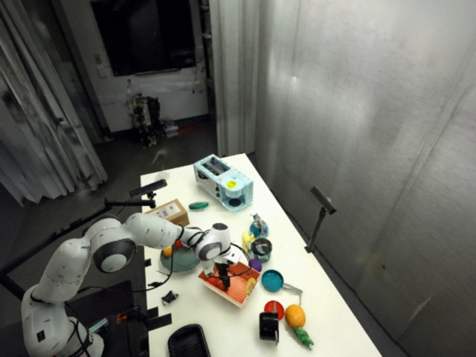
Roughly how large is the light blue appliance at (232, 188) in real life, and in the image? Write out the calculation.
Physical span ≈ 49.5 cm
Endpoints: (200, 160), (251, 204)
Span in pixels = √((251 − 200)² + (204 − 160)²) = 67 px
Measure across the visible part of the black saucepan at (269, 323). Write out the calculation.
Physical span ≈ 8.3 cm
Endpoints: (258, 323), (278, 323)
Span in pixels = 278 − 258 = 20 px
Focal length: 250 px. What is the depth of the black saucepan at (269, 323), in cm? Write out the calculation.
Distance = focal length × physical span ÷ span in pixels = 250 × 8.3 ÷ 20 = 103.8 cm
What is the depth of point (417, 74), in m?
1.087
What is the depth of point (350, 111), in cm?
149.0
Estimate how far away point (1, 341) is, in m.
1.106
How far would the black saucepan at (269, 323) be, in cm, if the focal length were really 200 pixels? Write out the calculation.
Distance = focal length × physical span ÷ span in pixels = 200 × 8.3 ÷ 20 = 83.0 cm
